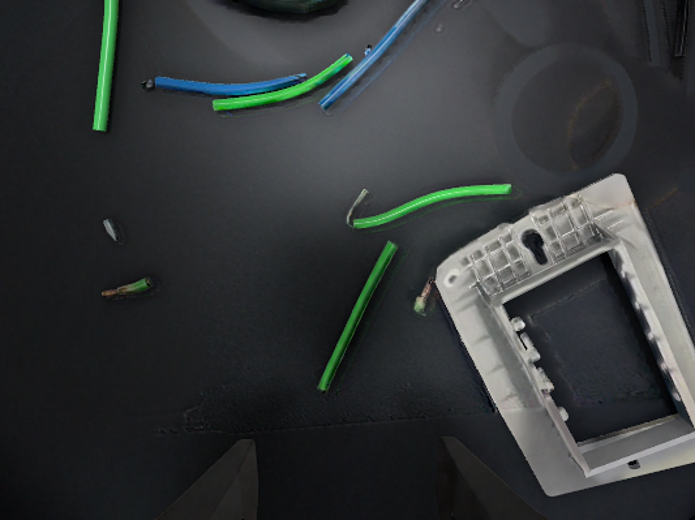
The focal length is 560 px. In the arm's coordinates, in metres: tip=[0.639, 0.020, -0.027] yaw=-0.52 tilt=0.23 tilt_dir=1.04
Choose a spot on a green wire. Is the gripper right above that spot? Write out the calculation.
Green wire: at (111, 38)
Where the gripper would land: (344, 351)
Gap right in the picture ≈ -0.071 m
Gap up in the picture ≈ 0.099 m
Picture right, in the arm's axes = (cos(yaw), sin(yaw)) = (cos(-0.52), sin(-0.52)) = (0.868, -0.497)
Picture up, in the arm's axes = (-sin(yaw), cos(yaw)) = (0.497, 0.868)
Move = gap right * picture right + gap up * picture up = -0.071 * (0.868, -0.497) + 0.099 * (0.497, 0.868) = (-0.012, 0.121) m
Goal = tip + move = (0.639, 0.020) + (-0.012, 0.121) = (0.627, 0.141) m
Length of the move = sqrt((-0.012)^2 + 0.121^2) = 0.122 m
Lined up (within 0.02 m)? 0.122 >= 0.02, so no
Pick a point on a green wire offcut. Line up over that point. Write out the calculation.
Green wire offcut: at (377, 275)
Where the gripper would land: (344, 351)
Gap right in the picture ≈ 0.011 m
Gap up in the picture ≈ 0.026 m
Picture right, in the arm's axes = (cos(yaw), sin(yaw)) = (cos(-0.52), sin(-0.52)) = (0.868, -0.497)
Picture up, in the arm's axes = (-sin(yaw), cos(yaw)) = (0.497, 0.868)
Move = gap right * picture right + gap up * picture up = 0.011 * (0.868, -0.497) + 0.026 * (0.497, 0.868) = (0.022, 0.017) m
Goal = tip + move = (0.639, 0.020) + (0.022, 0.017) = (0.661, 0.037) m
Length of the move = sqrt(0.022^2 + 0.017^2) = 0.028 m
Already lined up (within 0.02 m)? 0.028 >= 0.02, so no
